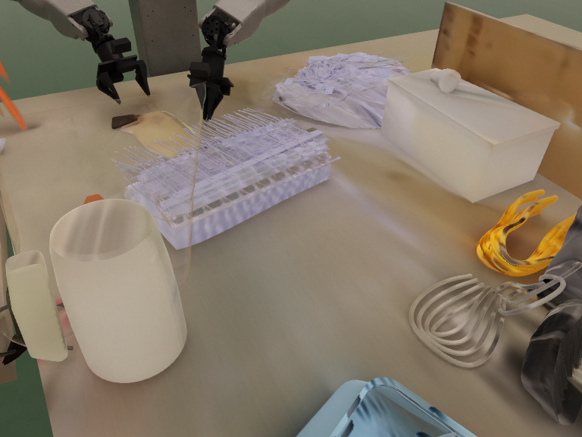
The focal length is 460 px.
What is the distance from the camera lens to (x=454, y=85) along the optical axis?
3.491 feet

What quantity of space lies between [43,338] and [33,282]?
9.4cm

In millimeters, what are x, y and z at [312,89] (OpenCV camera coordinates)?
(59, -352, 1266)

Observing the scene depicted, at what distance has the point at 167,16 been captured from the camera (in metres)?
1.461

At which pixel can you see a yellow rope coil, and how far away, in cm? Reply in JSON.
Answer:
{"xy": [557, 234], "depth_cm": 88.5}

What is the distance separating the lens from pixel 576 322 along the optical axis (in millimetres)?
655

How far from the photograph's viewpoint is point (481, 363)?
68.7 cm

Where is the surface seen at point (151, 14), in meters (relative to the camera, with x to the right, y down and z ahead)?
(-0.430, -0.629, 1.436)

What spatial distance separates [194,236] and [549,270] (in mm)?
618

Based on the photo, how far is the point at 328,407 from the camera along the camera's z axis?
24.16 inches

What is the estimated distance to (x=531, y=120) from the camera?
3.224 feet

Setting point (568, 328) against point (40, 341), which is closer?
point (40, 341)

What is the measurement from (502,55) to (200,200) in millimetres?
781

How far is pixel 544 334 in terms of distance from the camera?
673mm

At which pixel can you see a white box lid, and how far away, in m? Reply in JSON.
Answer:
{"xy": [471, 115], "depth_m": 0.992}

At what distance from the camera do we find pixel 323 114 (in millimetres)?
1229

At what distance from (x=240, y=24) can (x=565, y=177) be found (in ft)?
2.774

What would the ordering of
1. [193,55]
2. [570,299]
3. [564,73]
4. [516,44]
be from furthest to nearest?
[193,55]
[516,44]
[564,73]
[570,299]

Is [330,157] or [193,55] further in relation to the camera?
[193,55]

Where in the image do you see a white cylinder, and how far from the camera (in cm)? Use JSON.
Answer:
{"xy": [128, 204], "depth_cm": 54.5}
